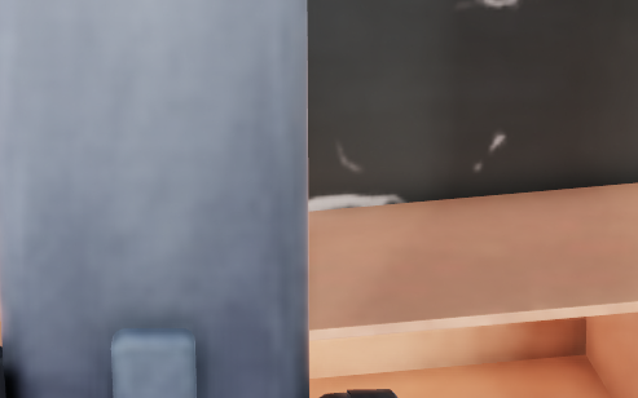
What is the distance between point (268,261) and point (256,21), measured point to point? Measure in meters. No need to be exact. 0.02
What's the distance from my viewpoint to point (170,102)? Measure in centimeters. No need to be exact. 8
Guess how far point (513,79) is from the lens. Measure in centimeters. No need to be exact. 22
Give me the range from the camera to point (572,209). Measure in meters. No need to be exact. 0.22
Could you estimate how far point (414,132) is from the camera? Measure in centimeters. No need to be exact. 22
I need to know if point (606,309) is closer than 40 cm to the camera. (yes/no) yes
